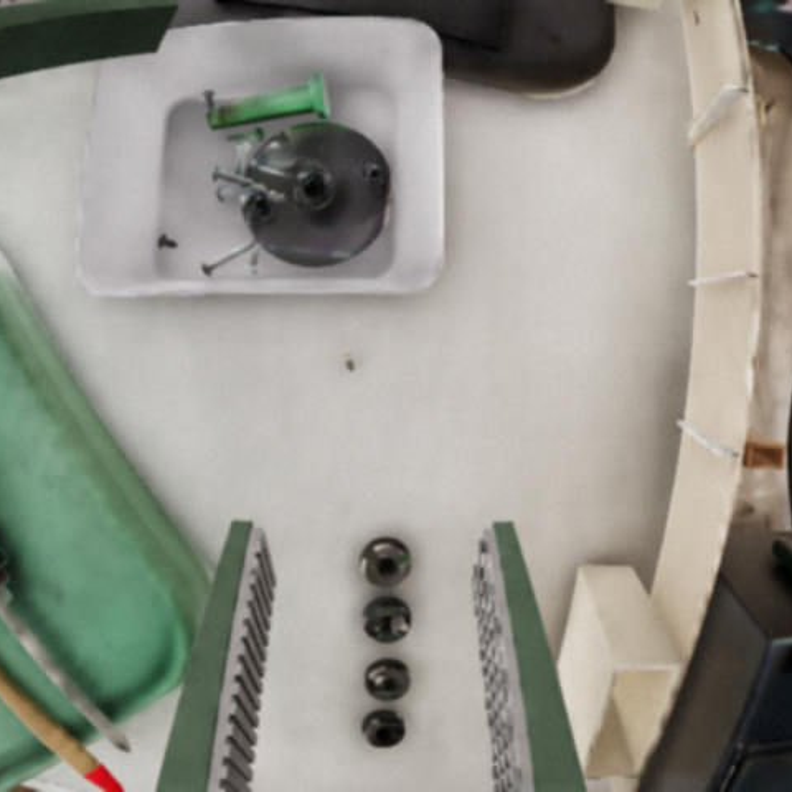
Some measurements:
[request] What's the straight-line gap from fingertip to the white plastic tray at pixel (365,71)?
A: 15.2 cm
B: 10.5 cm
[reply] A
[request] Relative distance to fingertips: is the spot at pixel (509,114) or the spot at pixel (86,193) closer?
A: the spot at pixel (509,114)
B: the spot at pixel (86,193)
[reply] B
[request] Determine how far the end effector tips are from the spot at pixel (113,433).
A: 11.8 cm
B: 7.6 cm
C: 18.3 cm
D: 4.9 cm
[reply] A
